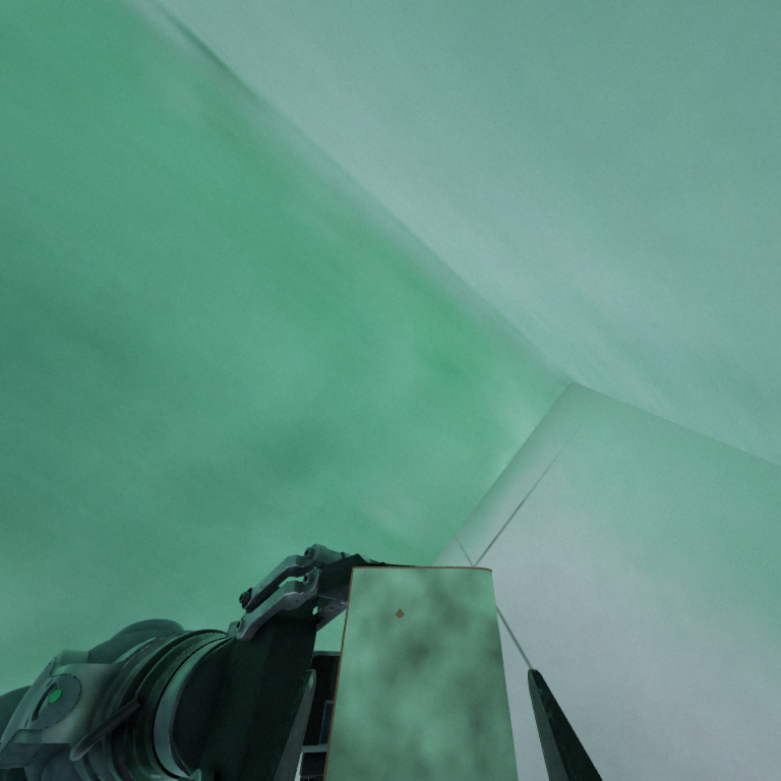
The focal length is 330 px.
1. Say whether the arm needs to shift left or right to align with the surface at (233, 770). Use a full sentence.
For alignment with the surface at (233, 770), the direction of travel is left.
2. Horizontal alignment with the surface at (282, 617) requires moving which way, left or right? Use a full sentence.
Relative to the end effector, the surface at (282, 617) falls on the left.
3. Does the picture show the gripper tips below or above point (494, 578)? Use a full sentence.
The gripper tips appear below point (494, 578) in the picture.
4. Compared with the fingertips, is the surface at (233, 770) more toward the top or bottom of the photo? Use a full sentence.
The surface at (233, 770) is nearer the bottom of the photo than the fingertips.
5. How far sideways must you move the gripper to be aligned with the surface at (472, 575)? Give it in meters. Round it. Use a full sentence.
Seen from the wrist camera, the surface at (472, 575) is offset from the fingertips by 0.02 meters right.
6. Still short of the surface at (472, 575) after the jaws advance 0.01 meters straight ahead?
yep
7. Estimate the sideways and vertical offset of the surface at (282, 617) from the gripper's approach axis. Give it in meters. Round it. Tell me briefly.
Move 0.07 meters left and 0.04 meters down.
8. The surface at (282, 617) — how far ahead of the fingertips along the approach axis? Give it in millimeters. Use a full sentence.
For the fingertips to be even with the surface at (282, 617), the arm must advance 51 millimeters.
